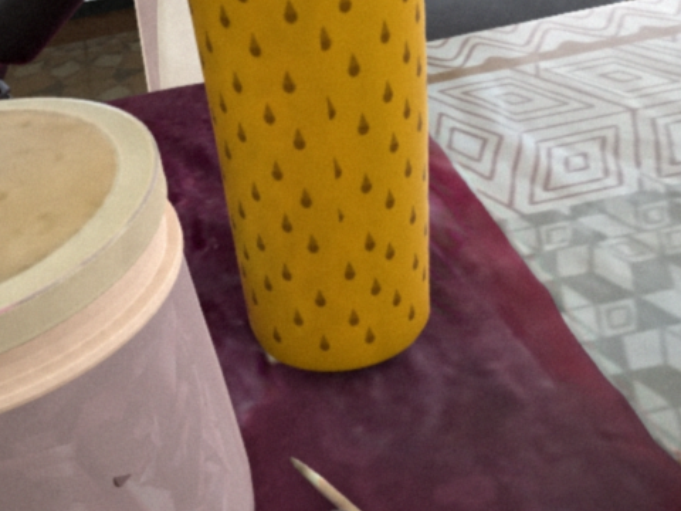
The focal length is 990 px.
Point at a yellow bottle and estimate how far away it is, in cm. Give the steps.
Pixel: (341, 215)
Edges: (218, 159), (428, 151)
Size in pixels = sqrt((428 - 218)^2 + (159 - 151)^2) = 210 px
Physical size ≈ 6.3 cm
Distance from the camera = focal length * physical size / size in pixels = 990 * 6.3 / 210 = 29.7 cm
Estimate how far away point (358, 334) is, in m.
0.314
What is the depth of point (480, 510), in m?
0.268
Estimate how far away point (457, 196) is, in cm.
40.5
